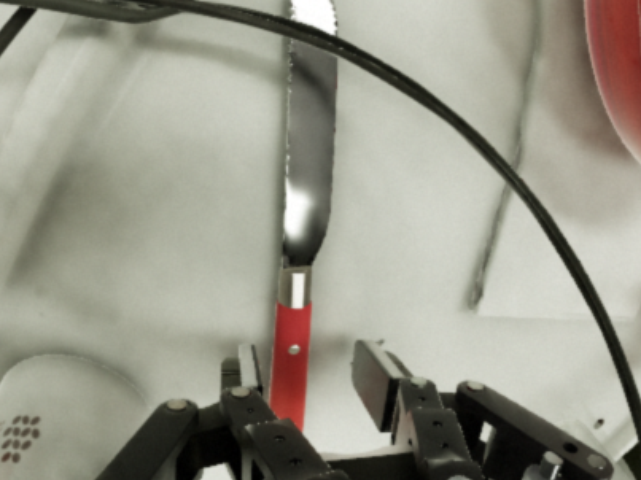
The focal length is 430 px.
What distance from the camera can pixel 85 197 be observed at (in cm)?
13.2

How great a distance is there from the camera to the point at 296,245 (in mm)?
152

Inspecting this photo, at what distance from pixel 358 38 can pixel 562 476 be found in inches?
5.61

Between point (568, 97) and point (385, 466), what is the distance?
0.156 m

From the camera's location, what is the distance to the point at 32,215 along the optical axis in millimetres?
122

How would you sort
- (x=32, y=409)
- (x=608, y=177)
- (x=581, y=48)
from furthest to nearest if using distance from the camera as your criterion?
(x=608, y=177)
(x=581, y=48)
(x=32, y=409)

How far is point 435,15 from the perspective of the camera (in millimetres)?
136

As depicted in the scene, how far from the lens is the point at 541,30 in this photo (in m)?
0.141

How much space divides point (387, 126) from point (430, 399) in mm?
91

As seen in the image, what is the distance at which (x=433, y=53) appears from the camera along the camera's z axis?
0.141 metres

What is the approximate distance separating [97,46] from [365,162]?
3.73 inches

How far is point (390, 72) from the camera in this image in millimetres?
109

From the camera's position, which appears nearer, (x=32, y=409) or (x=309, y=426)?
(x=32, y=409)

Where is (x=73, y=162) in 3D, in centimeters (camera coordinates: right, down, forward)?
(-8.0, -2.9, 12.5)

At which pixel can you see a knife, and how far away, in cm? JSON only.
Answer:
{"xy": [295, 291], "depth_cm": 15.5}

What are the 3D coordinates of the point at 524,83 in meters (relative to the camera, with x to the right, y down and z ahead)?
(0.082, -0.064, 0.153)

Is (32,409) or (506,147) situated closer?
(32,409)

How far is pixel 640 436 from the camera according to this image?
88 mm
